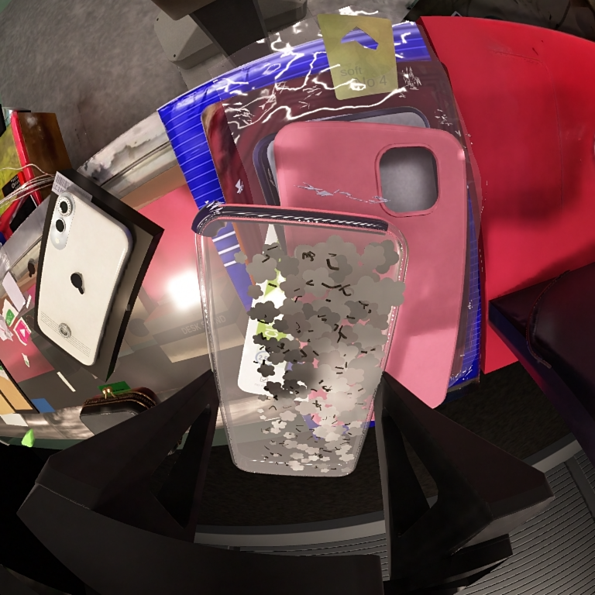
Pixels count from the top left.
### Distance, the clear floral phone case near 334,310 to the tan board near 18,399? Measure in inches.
21.3 inches.

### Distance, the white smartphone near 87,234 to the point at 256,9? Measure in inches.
22.0 inches.

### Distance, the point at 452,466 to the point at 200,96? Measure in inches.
7.8 inches.

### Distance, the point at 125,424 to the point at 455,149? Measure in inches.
5.7 inches.

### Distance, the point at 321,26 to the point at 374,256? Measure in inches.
3.9 inches.

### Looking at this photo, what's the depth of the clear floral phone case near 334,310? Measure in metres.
0.091 metres.

